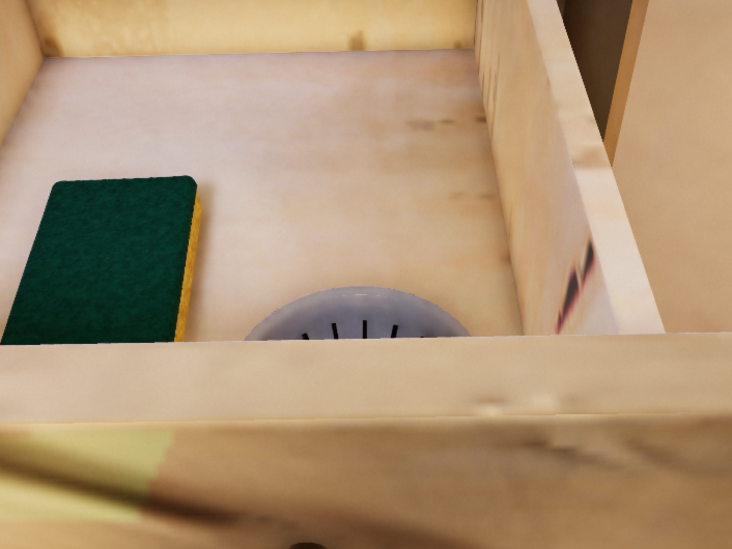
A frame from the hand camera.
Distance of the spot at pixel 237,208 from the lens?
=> 35.2 cm.
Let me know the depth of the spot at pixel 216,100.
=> 40.8 cm.
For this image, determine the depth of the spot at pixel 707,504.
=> 15.8 cm.
